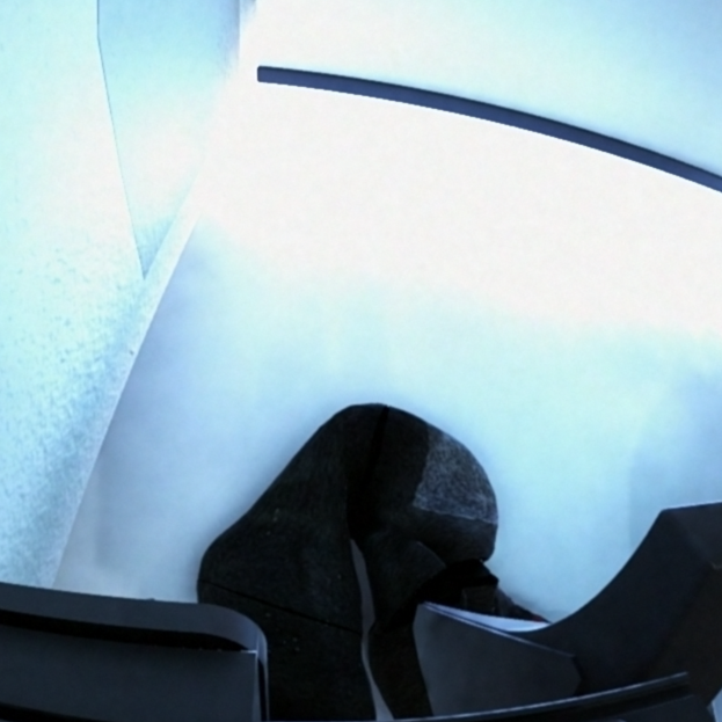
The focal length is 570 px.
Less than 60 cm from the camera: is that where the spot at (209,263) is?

yes

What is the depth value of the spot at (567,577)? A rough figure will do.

22 cm

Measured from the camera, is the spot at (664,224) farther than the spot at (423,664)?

yes

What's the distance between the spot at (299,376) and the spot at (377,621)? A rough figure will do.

12 cm

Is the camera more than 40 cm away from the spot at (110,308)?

no

